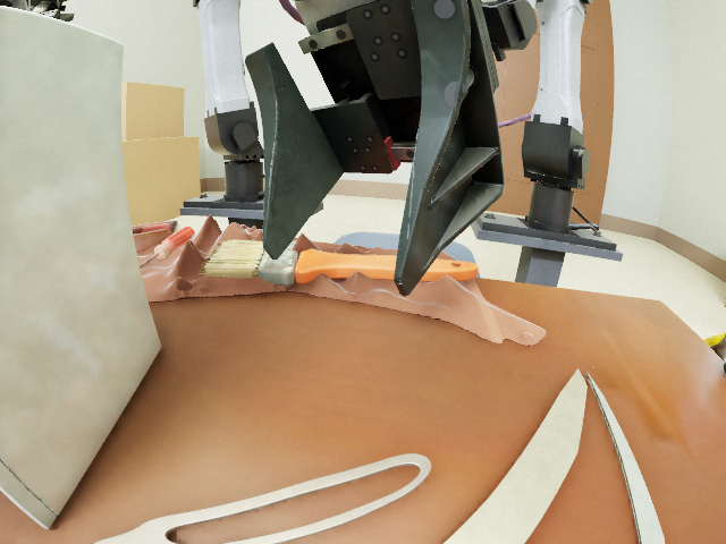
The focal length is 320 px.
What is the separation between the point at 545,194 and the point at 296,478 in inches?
16.38

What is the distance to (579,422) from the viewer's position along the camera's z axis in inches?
4.05

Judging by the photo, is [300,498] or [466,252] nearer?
[300,498]

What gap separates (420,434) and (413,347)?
0.198 feet

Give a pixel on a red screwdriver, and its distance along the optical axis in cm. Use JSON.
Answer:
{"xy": [182, 237], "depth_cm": 28.7}

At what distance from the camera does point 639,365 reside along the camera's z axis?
14.1 cm

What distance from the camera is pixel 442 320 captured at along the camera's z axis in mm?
192

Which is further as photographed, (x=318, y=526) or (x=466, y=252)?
(x=466, y=252)

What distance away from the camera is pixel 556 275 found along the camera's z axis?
0.403 meters

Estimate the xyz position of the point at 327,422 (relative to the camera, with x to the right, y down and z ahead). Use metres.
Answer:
(-0.014, 0.060, 0.117)

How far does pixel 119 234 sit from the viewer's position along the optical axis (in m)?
0.110

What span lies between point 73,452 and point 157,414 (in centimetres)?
4.3

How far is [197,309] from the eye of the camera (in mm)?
191

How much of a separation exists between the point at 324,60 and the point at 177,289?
181 millimetres

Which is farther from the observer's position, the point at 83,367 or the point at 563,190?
the point at 563,190

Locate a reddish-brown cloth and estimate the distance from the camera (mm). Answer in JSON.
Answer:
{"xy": [186, 258], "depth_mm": 227}

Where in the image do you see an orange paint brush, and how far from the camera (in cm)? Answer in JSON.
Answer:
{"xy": [236, 251], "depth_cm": 24.2}

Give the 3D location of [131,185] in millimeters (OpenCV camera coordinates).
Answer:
(-926, -346, 1014)

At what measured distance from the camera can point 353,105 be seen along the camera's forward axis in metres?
0.160

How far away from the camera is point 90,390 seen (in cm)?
8.3
